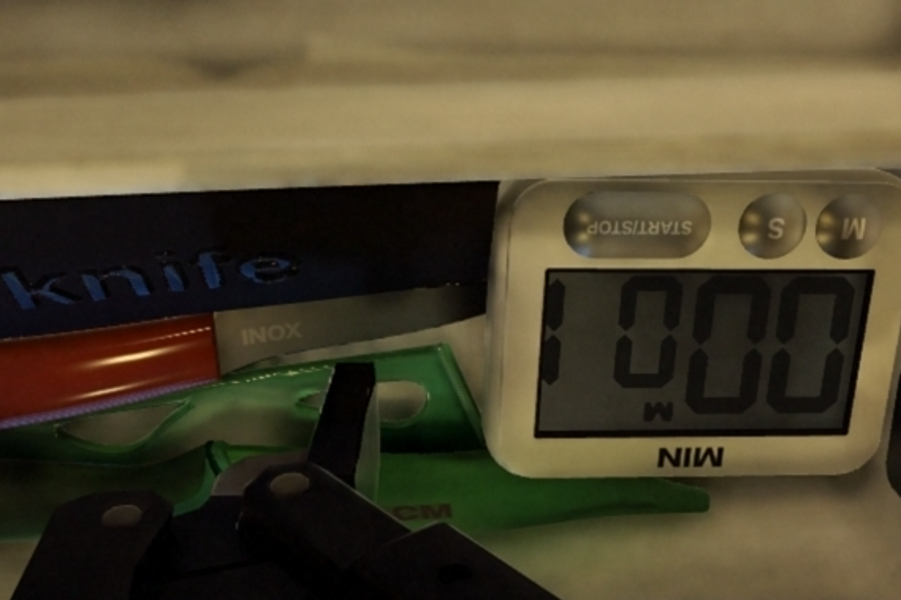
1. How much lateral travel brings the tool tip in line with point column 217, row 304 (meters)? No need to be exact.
About 0.08m to the left, I think.
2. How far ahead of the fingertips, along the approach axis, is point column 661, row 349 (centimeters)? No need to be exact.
Estimated 1cm.
